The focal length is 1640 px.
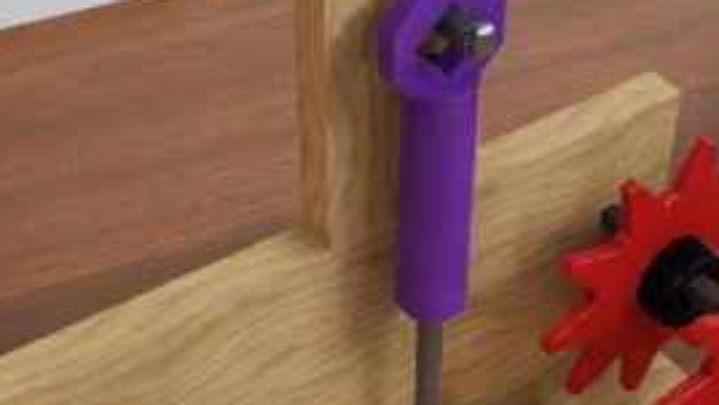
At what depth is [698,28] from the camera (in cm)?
64.8

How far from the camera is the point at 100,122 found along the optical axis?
0.599 meters

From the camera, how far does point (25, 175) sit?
22.68 inches

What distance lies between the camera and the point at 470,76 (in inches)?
14.11

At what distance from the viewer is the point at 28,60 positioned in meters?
0.628

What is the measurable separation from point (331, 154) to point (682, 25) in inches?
12.44

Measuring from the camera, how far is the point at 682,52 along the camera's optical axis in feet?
2.084

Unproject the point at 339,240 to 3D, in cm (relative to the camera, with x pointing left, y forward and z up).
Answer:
(0.5, 38.8, -0.9)

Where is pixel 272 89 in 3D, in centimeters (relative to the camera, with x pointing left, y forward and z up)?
(3.2, 61.5, 4.2)

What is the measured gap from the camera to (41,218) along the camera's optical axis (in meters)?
0.559

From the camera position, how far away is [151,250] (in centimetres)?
54.7

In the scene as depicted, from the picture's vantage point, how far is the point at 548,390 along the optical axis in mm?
481

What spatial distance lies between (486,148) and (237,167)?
178mm

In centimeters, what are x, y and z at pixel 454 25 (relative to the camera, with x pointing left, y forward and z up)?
(-2.0, 34.1, 3.7)
